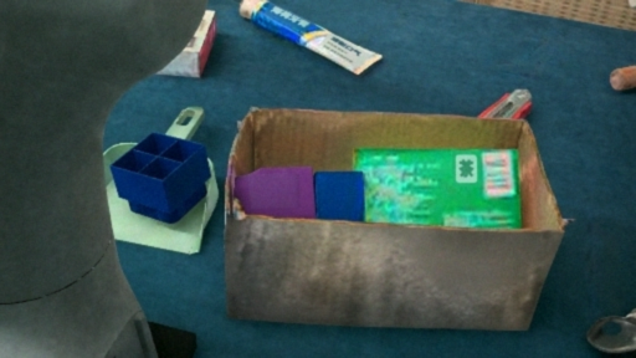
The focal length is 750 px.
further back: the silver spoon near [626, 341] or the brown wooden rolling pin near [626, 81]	the brown wooden rolling pin
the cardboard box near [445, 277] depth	59 cm
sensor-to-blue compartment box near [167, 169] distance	70 cm
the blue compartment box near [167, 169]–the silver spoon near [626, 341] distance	43 cm
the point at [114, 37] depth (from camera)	31 cm
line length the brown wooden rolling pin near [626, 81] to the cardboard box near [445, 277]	48 cm
